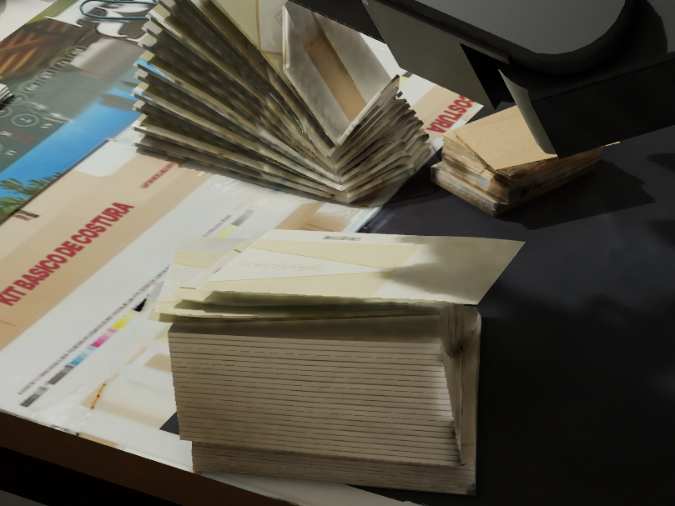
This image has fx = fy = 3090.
Would the surface at (479, 39) be more than 4 metres from the camera in this shot? (yes/no) Answer: No.
I'm trying to tell which is farther from the camera, the surface at (393, 16) or the surface at (380, 152). Answer: surface at (380, 152)
How far back from the lens is the cream envelopes at (289, 250)? I need it in m. Answer: 2.03
Estimate the distance from the camera to the surface at (73, 425). I need it in m. Answer: 1.98
Checking: how far is the surface at (73, 425) from the cream envelopes at (289, 250)? I need it in m. Answer: 0.19
please estimate depth for the surface at (241, 161)
I need it in m. Answer: 2.26
Depth comparison between the surface at (394, 37) and the surface at (126, 123): which is farther? Answer: surface at (126, 123)
